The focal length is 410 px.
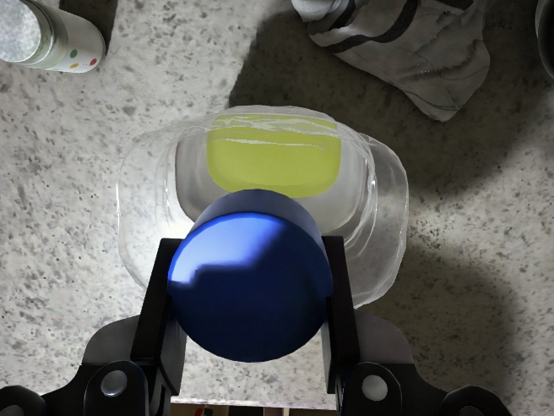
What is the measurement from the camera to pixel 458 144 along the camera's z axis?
39.4 cm

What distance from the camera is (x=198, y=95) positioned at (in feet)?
1.24

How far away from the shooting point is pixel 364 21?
29.5 cm

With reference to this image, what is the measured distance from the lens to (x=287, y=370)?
0.47m

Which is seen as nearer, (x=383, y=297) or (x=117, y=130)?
(x=117, y=130)

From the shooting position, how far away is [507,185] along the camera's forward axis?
1.334 ft

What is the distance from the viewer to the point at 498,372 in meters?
0.47

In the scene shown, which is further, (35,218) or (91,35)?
(35,218)

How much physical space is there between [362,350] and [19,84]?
40.0 centimetres

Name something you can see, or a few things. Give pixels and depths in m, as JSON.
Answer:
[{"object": "small spice jar", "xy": [85, 55], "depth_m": 0.330}]

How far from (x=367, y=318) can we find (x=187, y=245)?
4.8cm

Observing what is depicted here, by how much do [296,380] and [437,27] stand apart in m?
0.38

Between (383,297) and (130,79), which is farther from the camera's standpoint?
(383,297)

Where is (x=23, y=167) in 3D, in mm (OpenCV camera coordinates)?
(-241, -38, 395)

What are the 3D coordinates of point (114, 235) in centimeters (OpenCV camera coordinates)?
(-16.2, 2.7, 41.6)

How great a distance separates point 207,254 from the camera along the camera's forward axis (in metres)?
0.10

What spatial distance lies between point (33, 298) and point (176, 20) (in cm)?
31.5

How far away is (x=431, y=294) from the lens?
0.44 m
